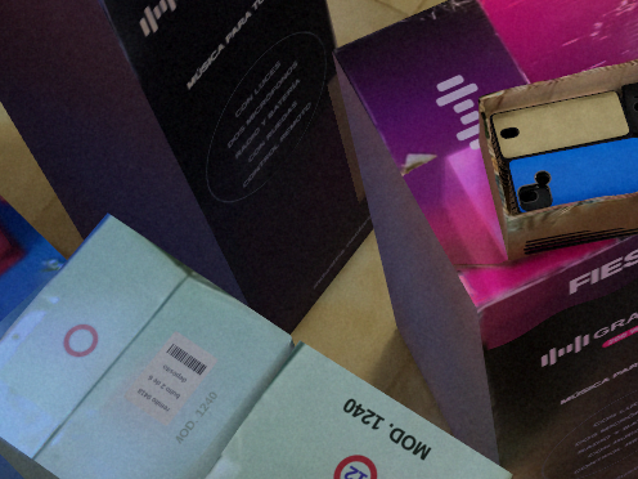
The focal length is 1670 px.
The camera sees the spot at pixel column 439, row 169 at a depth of 2.09 m.
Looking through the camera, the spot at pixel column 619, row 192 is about 1.91 m away.
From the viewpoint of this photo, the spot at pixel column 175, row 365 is 2.14 m away.
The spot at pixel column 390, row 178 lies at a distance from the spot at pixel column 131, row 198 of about 0.63 m.
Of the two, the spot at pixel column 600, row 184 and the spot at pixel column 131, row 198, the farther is the spot at pixel column 131, row 198.
